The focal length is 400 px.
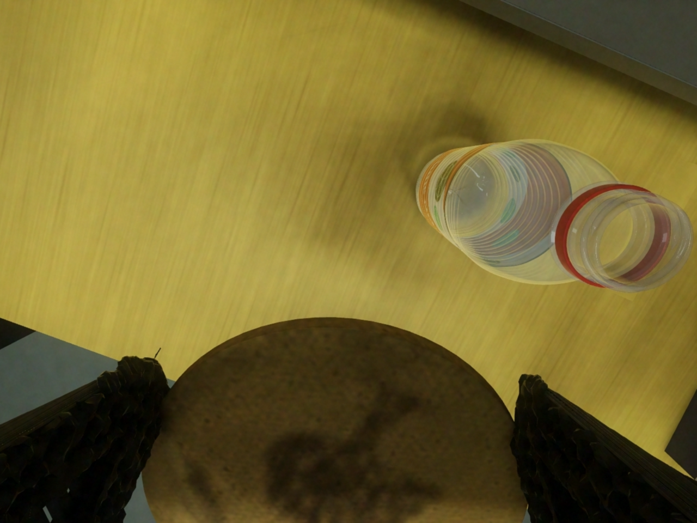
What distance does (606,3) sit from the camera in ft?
0.563

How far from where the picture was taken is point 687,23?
0.565 feet

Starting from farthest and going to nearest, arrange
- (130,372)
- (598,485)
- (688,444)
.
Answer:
(688,444) → (130,372) → (598,485)

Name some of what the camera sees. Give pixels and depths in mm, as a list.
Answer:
- clear bottle (520,193): 138 mm

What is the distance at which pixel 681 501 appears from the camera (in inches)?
2.04

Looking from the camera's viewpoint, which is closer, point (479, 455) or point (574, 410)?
point (574, 410)

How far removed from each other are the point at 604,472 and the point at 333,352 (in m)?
0.053

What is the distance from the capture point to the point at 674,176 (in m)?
0.315

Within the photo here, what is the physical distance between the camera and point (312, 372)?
0.092 meters

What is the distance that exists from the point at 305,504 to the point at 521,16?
210mm

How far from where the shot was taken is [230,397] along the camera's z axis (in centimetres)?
9.5

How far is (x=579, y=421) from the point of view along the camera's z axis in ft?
0.238

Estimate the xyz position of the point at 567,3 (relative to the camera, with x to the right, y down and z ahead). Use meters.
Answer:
(0.095, -0.112, 0.172)

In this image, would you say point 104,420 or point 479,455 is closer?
point 104,420

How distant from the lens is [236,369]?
92 mm

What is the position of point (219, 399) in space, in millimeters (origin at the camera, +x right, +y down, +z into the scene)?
(-31, 33, 95)

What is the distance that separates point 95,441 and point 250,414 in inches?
1.27

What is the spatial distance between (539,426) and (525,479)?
1.5 centimetres
